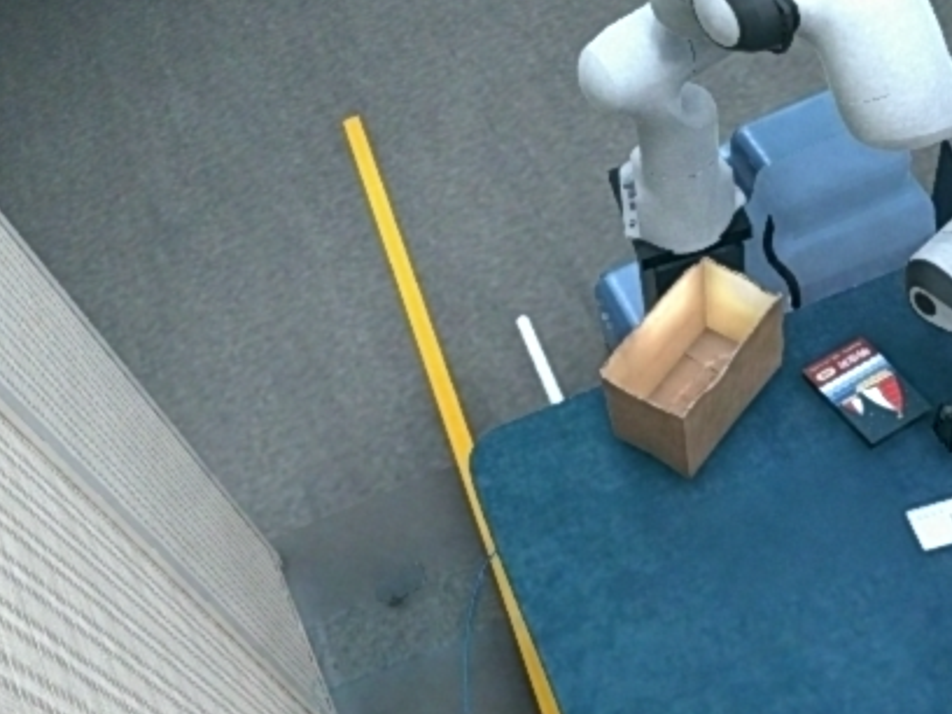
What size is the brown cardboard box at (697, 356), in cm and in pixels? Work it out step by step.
Real span ~ 26.7 cm
Opposite edges: (630, 443), (755, 284)
Span in the image = sqrt((755 - 630)**2 + (443 - 284)**2) = 202 px
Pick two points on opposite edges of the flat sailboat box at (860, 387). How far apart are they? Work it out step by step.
Real span ~ 14.8 cm
Opposite edges: (828, 354), (902, 429)
Span in the image = sqrt((902 - 828)**2 + (429 - 354)**2) = 105 px
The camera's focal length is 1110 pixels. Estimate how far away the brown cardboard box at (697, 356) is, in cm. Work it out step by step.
Distance from the camera = focal length * real span / span in the image = 1110 * 26.7 / 202 = 146.7 cm
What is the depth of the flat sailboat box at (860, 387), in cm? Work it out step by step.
Distance from the camera = focal length * real span / span in the image = 1110 * 14.8 / 105 = 156.5 cm
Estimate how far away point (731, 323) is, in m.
1.578
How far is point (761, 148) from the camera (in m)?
1.739
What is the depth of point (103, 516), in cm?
135.1
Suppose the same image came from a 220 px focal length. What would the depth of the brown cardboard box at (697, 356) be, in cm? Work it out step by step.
Distance from the camera = focal length * real span / span in the image = 220 * 26.7 / 202 = 29.1 cm
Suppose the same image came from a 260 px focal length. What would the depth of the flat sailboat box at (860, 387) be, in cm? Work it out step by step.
Distance from the camera = focal length * real span / span in the image = 260 * 14.8 / 105 = 36.6 cm
